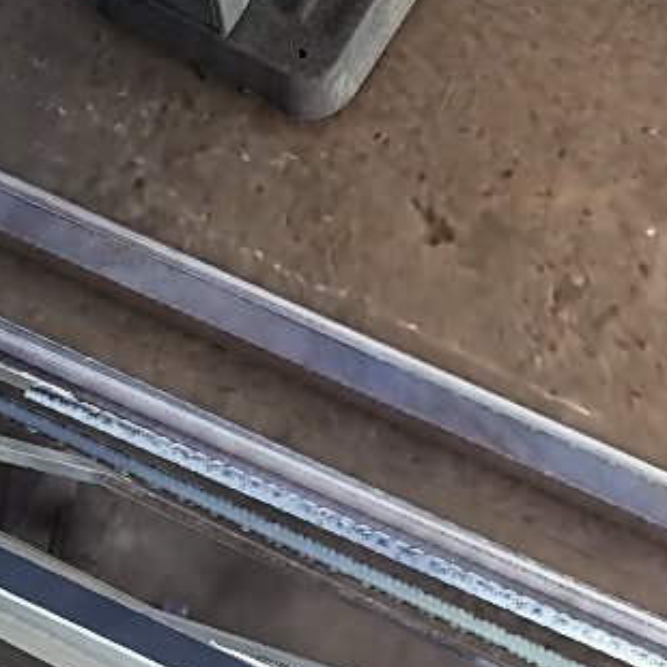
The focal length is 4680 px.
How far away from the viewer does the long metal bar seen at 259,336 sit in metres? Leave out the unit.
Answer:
4.17
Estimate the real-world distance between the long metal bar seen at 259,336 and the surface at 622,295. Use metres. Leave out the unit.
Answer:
0.33
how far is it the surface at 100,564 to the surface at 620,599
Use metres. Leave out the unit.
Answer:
0.46
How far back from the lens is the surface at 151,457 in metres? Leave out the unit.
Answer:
4.16
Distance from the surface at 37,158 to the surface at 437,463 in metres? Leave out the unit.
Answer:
0.48
